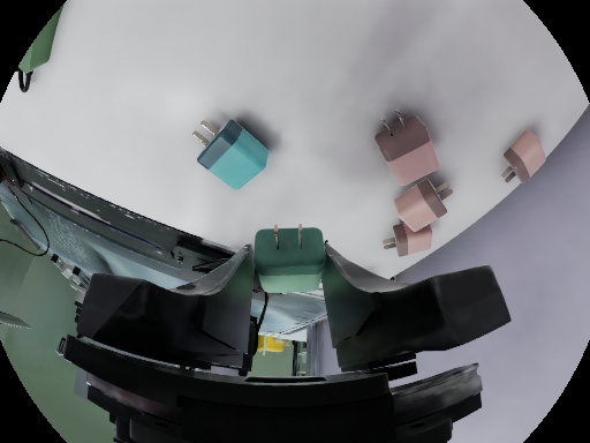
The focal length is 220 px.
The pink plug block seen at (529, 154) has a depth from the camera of 0.117 meters.
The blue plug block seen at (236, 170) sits 0.164 meters from the camera.
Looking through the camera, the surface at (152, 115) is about 0.149 meters away.
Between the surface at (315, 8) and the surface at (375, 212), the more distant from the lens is the surface at (375, 212).
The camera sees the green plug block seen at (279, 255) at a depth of 0.119 meters.
